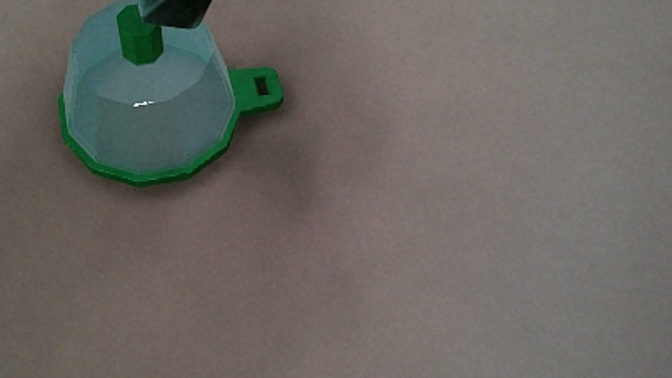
Query: Which one's further back, the spot at pixel <436, 95> or the dome at pixel <190, 102>?
Result: Looks like the spot at pixel <436, 95>.
Query: How far into the scene is the spot at pixel <669, 317>, counting from the camera?
Result: The camera is 0.352 meters from the spot at pixel <669, 317>.
Query: How much distance separates the camera from the spot at pixel <391, 222>?
Result: The spot at pixel <391, 222> sits about 0.362 meters away.
Query: How far away does the spot at pixel <119, 287> sit from the point where this was shot?
Result: About 0.336 meters.
Query: Estimate the real-world distance between the spot at pixel <669, 317> and the dome at pixel <190, 102>.
Result: Around 0.200 meters, point to point.
Query: What's the depth of the spot at pixel <202, 337> in this frame?
Result: It's about 0.329 meters away.
Query: I need to know: is the spot at pixel <47, 308> over 0.18 meters from the camera?
Result: yes
